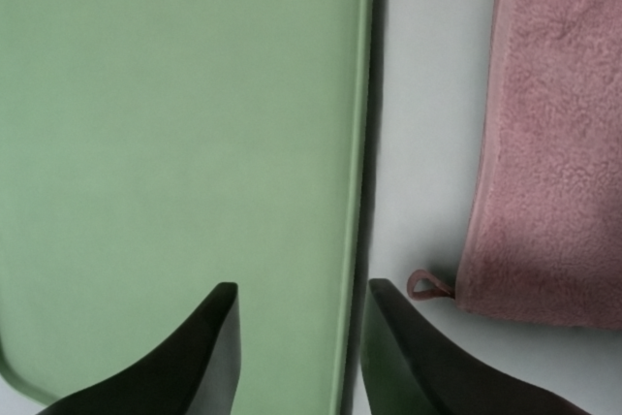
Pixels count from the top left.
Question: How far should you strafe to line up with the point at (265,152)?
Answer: Left: 1.5 centimeters

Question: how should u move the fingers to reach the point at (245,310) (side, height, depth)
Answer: Left: 2.7 centimeters, then down: 6.9 centimeters, then forward: 9.5 centimeters

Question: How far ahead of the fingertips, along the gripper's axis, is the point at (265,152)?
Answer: ~10.4 centimeters

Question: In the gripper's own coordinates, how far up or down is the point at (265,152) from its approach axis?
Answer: Up: 1.2 centimeters

